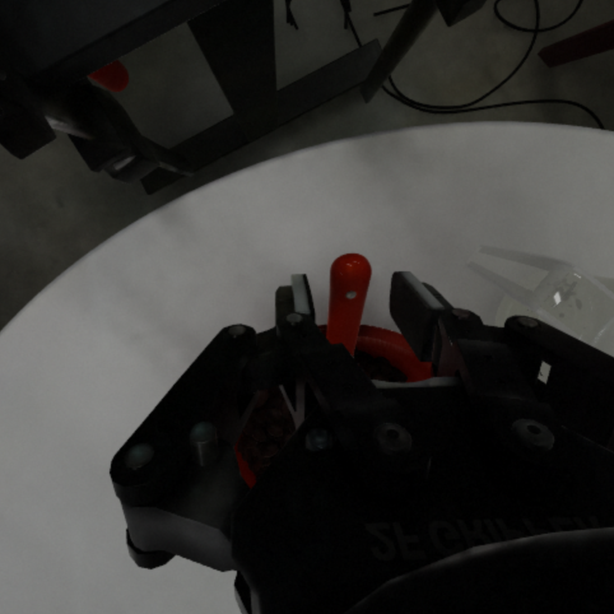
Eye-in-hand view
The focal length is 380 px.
[request] Of point (x=73, y=224) and the red handled spoon seen at (x=343, y=319), which sits deeper in the scene?
[reply] point (x=73, y=224)
[request] Which is the more distant of point (x=354, y=499) and point (x=107, y=23)?
[reply] point (x=107, y=23)
[request] What distance is point (x=533, y=424) from the camera at?
[reply] 76 mm
[request] What distance is there between point (x=199, y=506) and the red handled spoon seen at (x=343, y=319)?
[reply] 113 mm
[request] What depth does the camera see point (x=199, y=506) at?
[reply] 76 mm
